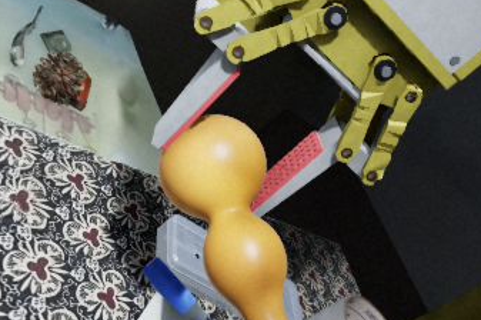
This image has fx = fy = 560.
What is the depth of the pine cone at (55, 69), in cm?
64.8
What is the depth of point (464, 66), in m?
0.251
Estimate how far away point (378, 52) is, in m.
0.256
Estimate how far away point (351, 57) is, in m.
0.258
